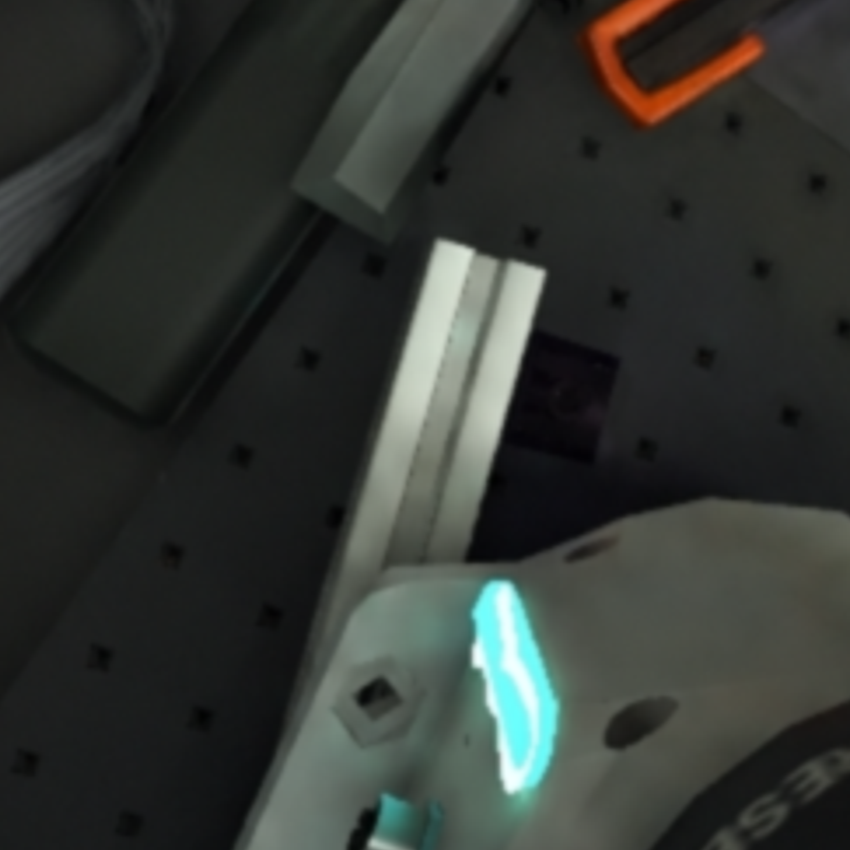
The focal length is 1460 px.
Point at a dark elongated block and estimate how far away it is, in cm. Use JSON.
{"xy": [330, 43], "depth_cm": 31.3}
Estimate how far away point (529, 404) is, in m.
0.319
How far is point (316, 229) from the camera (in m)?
0.344
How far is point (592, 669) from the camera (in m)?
0.226
